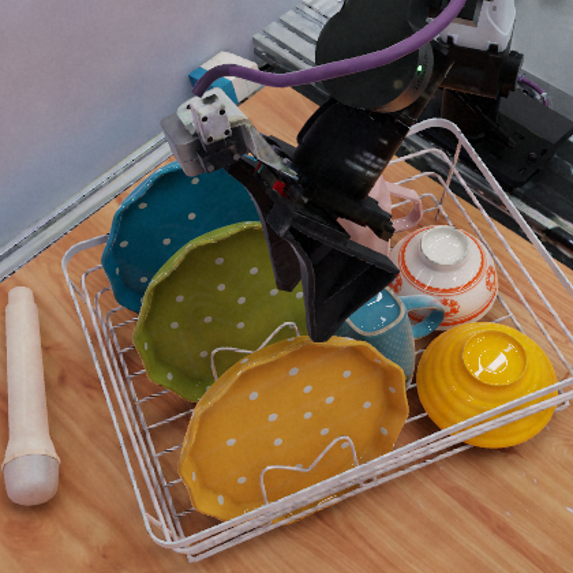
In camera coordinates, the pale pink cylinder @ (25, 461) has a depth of 0.760 m.
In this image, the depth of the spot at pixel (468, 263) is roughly 0.814 m.
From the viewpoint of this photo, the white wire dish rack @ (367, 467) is 0.668 m away.
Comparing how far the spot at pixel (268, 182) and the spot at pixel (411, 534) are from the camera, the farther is the spot at pixel (411, 534).
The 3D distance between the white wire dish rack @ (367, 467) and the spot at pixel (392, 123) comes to 0.271 m.
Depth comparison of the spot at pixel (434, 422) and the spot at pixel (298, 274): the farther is the spot at pixel (434, 422).
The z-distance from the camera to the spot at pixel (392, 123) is 0.544 m.
